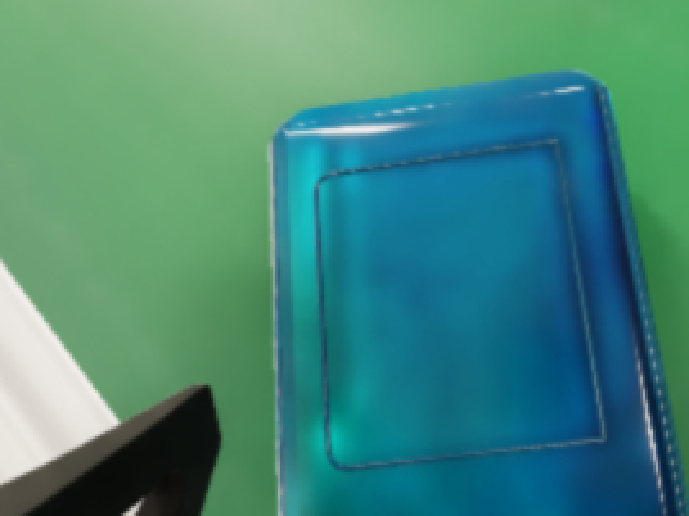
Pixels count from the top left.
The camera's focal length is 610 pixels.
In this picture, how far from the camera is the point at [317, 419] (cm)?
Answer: About 14.4 cm from the camera.
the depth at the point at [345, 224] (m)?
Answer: Estimated at 0.150 m.
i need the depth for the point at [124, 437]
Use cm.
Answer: Roughly 9.5 cm.
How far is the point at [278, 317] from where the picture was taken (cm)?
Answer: 15.2 cm.
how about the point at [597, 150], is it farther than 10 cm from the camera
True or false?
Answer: True
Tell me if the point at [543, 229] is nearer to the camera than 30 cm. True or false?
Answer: True
